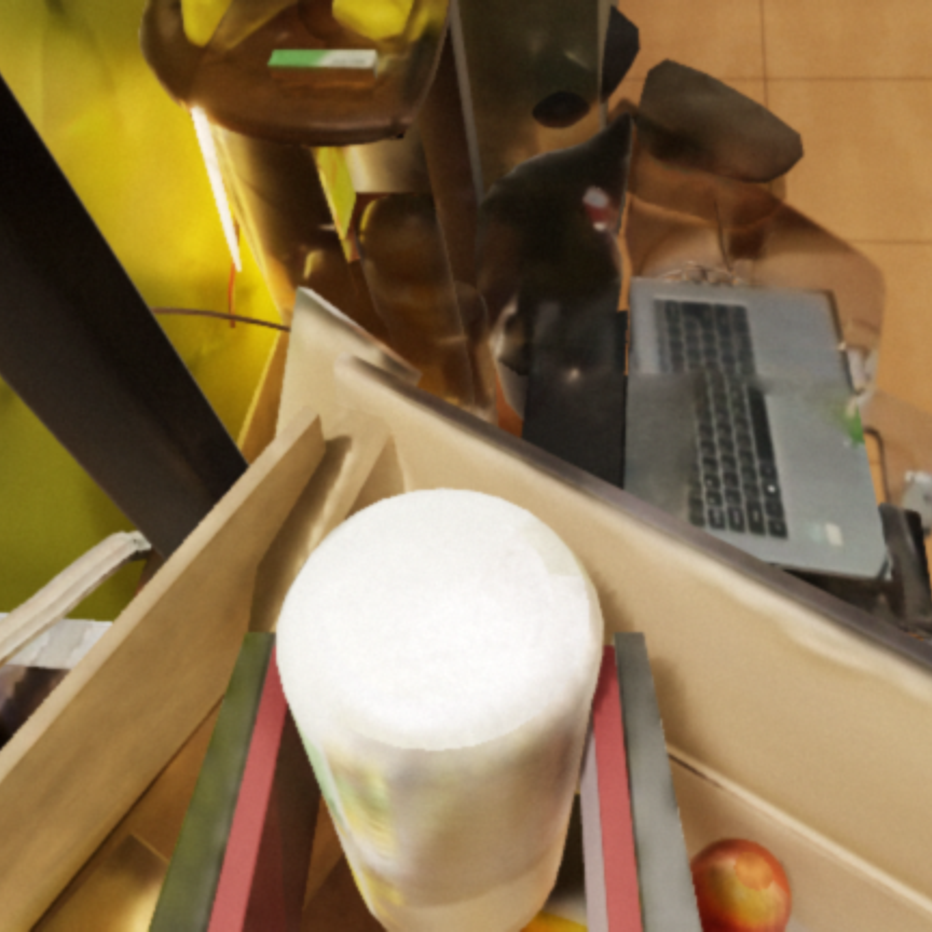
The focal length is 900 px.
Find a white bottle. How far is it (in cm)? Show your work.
Location: (497, 659)
Endpoints: (291, 710), (588, 710)
Size in the image = 588 - 291 = 297 px
Actual size ≈ 2.9 cm
Depth = focal length × actual size / size in the image = 900 × 2.9 / 297 = 8.8 cm
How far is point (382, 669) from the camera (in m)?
0.09
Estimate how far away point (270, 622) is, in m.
0.13
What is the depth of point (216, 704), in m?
0.17
